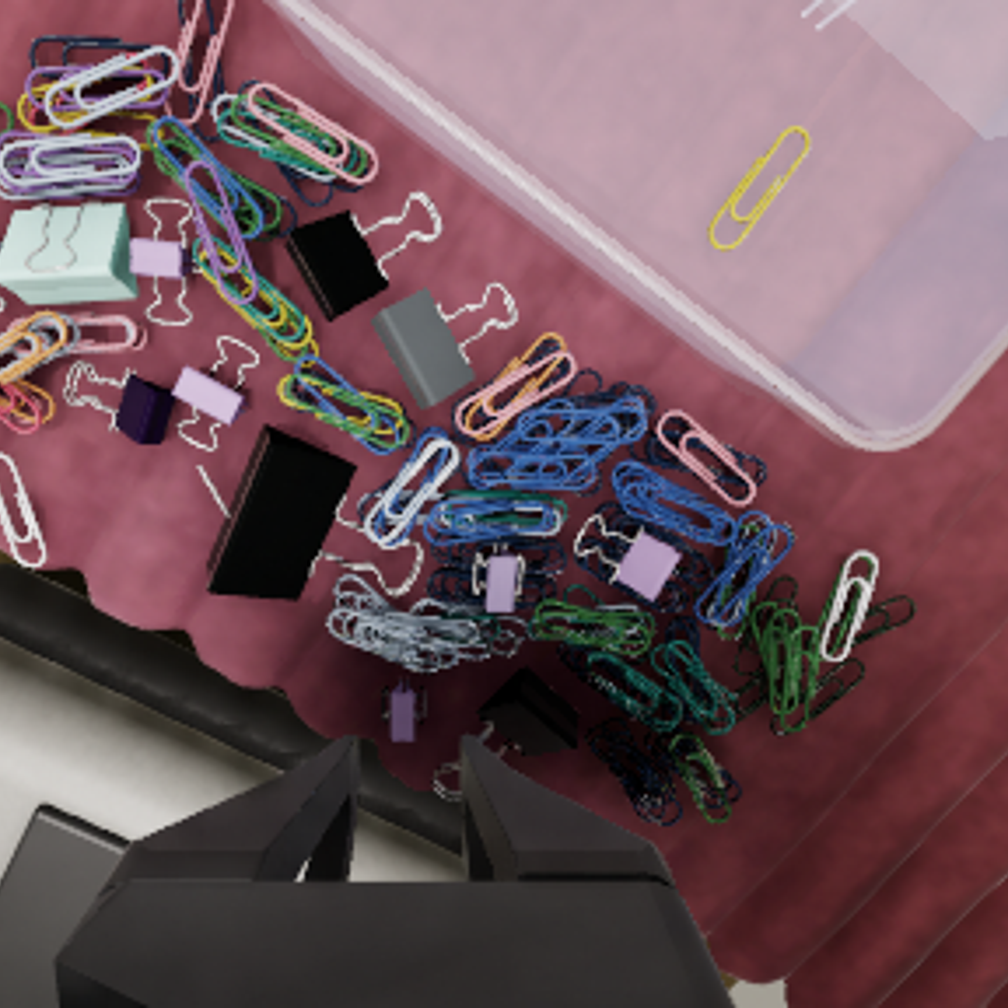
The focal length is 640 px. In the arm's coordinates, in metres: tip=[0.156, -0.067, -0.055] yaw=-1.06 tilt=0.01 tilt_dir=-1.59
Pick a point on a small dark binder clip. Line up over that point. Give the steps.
Small dark binder clip: pixel (134, 411)
Spot straight below the gripper: (410, 732)
Error right in the picture ≈ -0.063 m
Error up in the picture ≈ 0.082 m
Picture right, in the arm's axes = (cos(yaw), sin(yaw)) = (cos(-1.06), sin(-1.06)) = (0.489, -0.872)
Picture up, in the arm's axes = (-sin(yaw), cos(yaw)) = (0.872, 0.489)
Move = error right · picture right + error up · picture up = -0.063 · (0.489, -0.872) + 0.082 · (0.872, 0.489) = (0.041, 0.095) m
Target = tip + move = (0.156, -0.067) + (0.041, 0.095) = (0.197, 0.028) m
Length of the move = √(0.041² + 0.095²) = 0.103 m
Lined up before moving (within 0.02 m)? 0.103 ≥ 0.02, so no
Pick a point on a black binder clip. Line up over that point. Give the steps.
Black binder clip: pixel (334, 267)
Spot straight below the gripper: (410, 732)
Error right in the picture ≈ -0.016 m
Error up in the picture ≈ 0.113 m
Picture right, in the arm's axes = (cos(yaw), sin(yaw)) = (cos(-1.06), sin(-1.06)) = (0.489, -0.872)
Picture up, in the arm's axes = (-sin(yaw), cos(yaw)) = (0.872, 0.489)
Move = error right · picture right + error up · picture up = -0.016 · (0.489, -0.872) + 0.113 · (0.872, 0.489) = (0.091, 0.069) m
Target = tip + move = (0.156, -0.067) + (0.091, 0.069) = (0.247, 0.002) m
Length of the move = √(0.091² + 0.069²) = 0.114 m
Lined up before moving (within 0.02 m)? 0.114 ≥ 0.02, so no
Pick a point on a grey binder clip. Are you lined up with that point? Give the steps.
Grey binder clip: pixel (442, 376)
Spot straight below the gripper: (410, 732)
Error right in the picture ≈ 0.008 m
Error up in the picture ≈ 0.090 m
Picture right, in the arm's axes = (cos(yaw), sin(yaw)) = (cos(-1.06), sin(-1.06)) = (0.489, -0.872)
Picture up, in the arm's axes = (-sin(yaw), cos(yaw)) = (0.872, 0.489)
Move = error right · picture right + error up · picture up = 0.008 · (0.489, -0.872) + 0.090 · (0.872, 0.489) = (0.082, 0.037) m
Target = tip + move = (0.156, -0.067) + (0.082, 0.037) = (0.238, -0.030) m
Length of the move = √(0.082² + 0.037²) = 0.090 m
Lined up (within 0.02 m)? 0.090 ≥ 0.02, so no
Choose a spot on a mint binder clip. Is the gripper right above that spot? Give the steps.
Mint binder clip: pixel (47, 260)
Spot straight below the gripper: (410, 732)
Error right in the picture ≈ -0.076 m
Error up in the picture ≈ 0.114 m
Picture right, in the arm's axes = (cos(yaw), sin(yaw)) = (cos(-1.06), sin(-1.06)) = (0.489, -0.872)
Picture up, in the arm's axes = (-sin(yaw), cos(yaw)) = (0.872, 0.489)
Move = error right · picture right + error up · picture up = -0.076 · (0.489, -0.872) + 0.114 · (0.872, 0.489) = (0.062, 0.122) m
Target = tip + move = (0.156, -0.067) + (0.062, 0.122) = (0.218, 0.055) m
Length of the move = √(0.062² + 0.122²) = 0.137 m
Lined up (within 0.02 m)? 0.137 ≥ 0.02, so no
